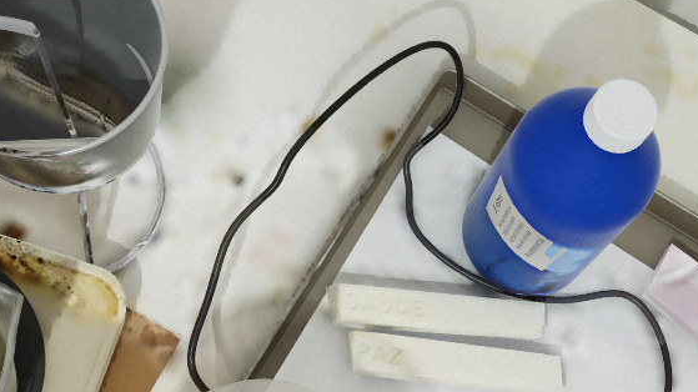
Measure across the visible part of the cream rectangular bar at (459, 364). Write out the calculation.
Real span ≈ 14.4 cm
Edge pixels: (349, 351), (561, 377)
Span in the image = √((561 - 349)² + (377 - 351)²) = 214 px
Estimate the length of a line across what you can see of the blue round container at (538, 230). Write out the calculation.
Real span ≈ 8.8 cm
Edge pixels: (500, 150), (612, 239)
Span in the image = √((612 - 500)² + (239 - 150)²) = 143 px
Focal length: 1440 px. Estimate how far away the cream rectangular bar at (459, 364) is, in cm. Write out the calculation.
Distance = focal length × real span / span in the image = 1440 × 14.4 / 214 = 96.9 cm
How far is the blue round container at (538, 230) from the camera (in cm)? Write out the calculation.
Distance = focal length × real span / span in the image = 1440 × 8.8 / 143 = 88.6 cm
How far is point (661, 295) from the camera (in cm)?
100.3
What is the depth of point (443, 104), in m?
1.05
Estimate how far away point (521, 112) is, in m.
1.02
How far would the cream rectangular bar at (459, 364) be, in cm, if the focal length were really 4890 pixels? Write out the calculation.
Distance = focal length × real span / span in the image = 4890 × 14.4 / 214 = 329.0 cm
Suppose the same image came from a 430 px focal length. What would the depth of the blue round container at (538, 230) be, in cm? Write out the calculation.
Distance = focal length × real span / span in the image = 430 × 8.8 / 143 = 26.5 cm
